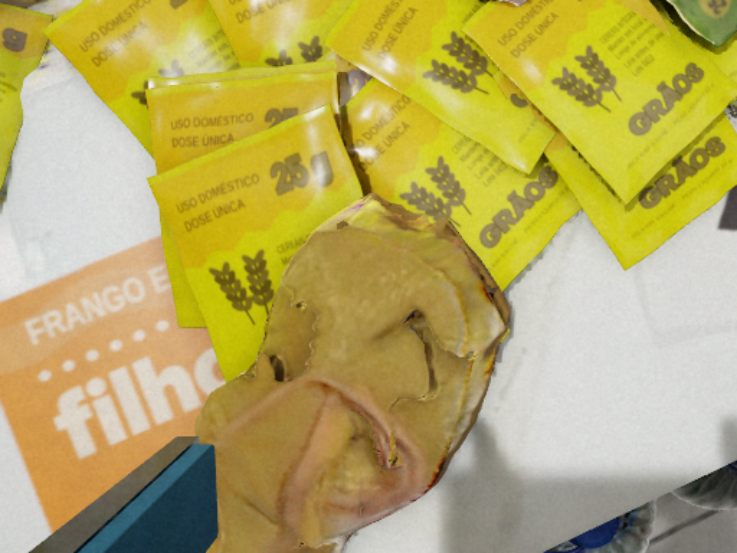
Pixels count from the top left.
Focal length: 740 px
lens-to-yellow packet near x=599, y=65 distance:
0.30 m
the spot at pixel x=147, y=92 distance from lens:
0.32 m
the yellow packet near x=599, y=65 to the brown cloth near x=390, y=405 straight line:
0.16 m
